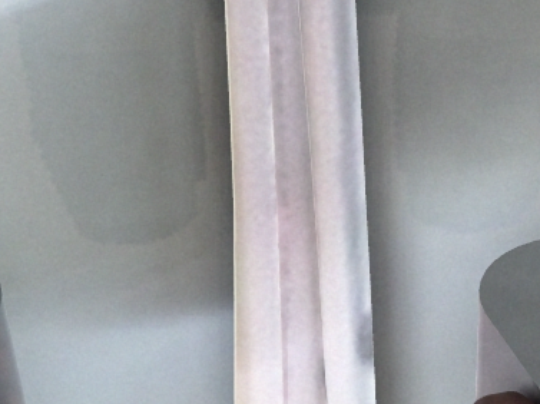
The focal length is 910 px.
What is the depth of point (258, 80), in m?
0.092
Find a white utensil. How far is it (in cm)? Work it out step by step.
Pixel: (278, 39)
Edges: (232, 167), (363, 163)
Apparent size = √((363 - 232)² + (167 - 163)²) = 131 px
True size ≈ 1.4 cm
Distance = focal length × true size / apparent size = 910 × 1.4 / 131 = 9.7 cm
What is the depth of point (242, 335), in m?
0.104
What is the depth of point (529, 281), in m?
0.070
